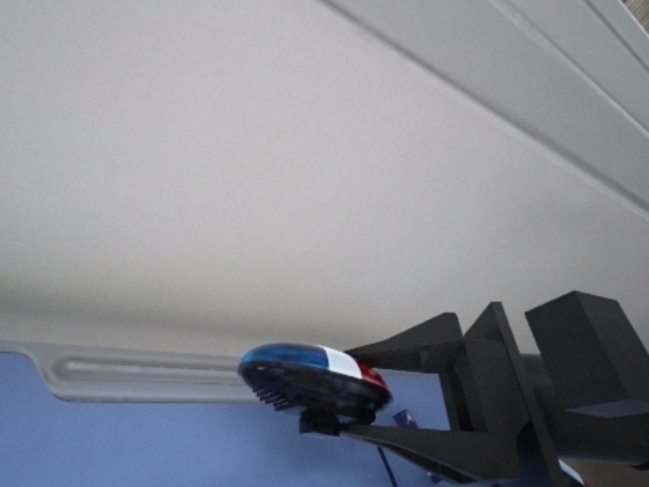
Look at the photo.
Operator: For the surface at (407,363) and the surface at (603,390), which is farther from the camera? Reply in plain English.
Robot: The surface at (407,363) is further away.
Operator: Tell me the distance from the viewpoint to the surface at (380,437). [centimetres] Reply in plain English.
Robot: It's about 21.0 cm away.
Operator: What's the as-the-crow-flies distance from the surface at (495,328) to the surface at (380,437) (centimetres)? Reply in plain English.
Robot: I'd say 9.8 cm.
Operator: How far is the surface at (607,456) from me, looking through this camera (centimetres)? Reply in plain English.
Robot: I'd say 21.8 cm.
Operator: If I'm looking through this camera, how far away is the surface at (506,352) (centimetres)? Reply in plain English.
Robot: 22.6 cm or so.
Operator: Checking: how far is the surface at (518,391) from my camera right now (centimetres)? Reply in plain English.
Robot: About 21.3 cm.
Operator: How far away from the viewer does the surface at (495,328) sit (centimetres)? Reply in plain English.
Robot: Depth: 24.0 cm.
